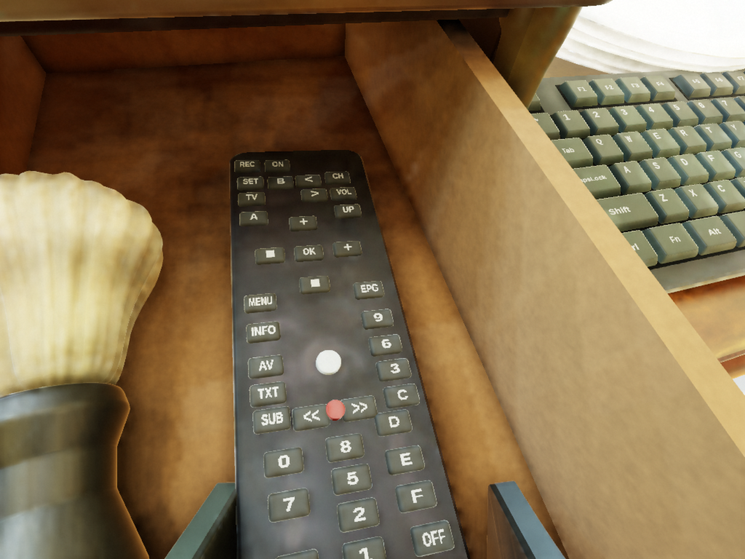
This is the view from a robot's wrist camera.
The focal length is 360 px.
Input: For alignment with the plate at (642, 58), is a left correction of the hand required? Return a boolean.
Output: False
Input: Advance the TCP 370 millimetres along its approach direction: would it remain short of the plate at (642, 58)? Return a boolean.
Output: False
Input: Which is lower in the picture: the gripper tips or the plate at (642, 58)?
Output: The gripper tips
